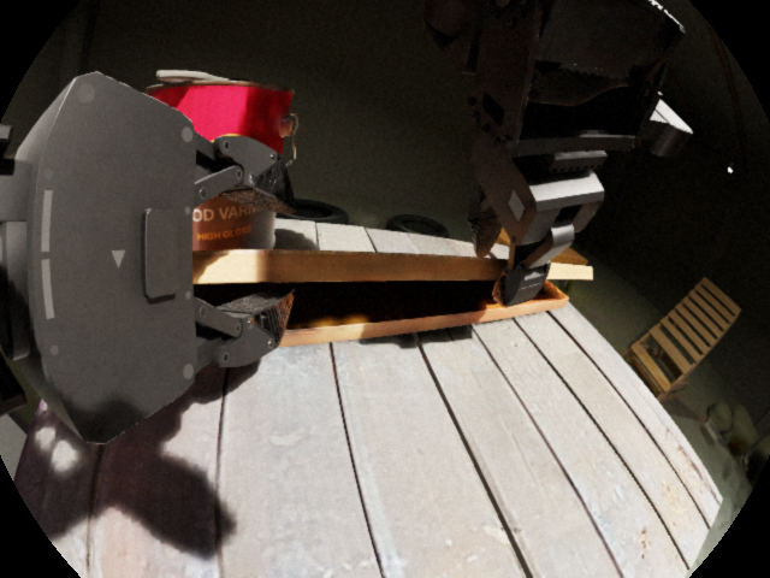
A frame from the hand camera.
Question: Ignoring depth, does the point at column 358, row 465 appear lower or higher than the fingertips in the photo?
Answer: lower

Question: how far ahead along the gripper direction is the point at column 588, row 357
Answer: 0.125 m

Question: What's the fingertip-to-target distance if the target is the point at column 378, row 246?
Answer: 0.238 m

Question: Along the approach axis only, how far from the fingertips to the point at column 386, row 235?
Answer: 0.284 m

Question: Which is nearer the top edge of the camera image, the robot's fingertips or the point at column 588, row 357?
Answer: the robot's fingertips

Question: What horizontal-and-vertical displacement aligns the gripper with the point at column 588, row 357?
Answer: right by 0.318 m / down by 0.127 m

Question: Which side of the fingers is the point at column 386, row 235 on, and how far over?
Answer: right by 0.038 m

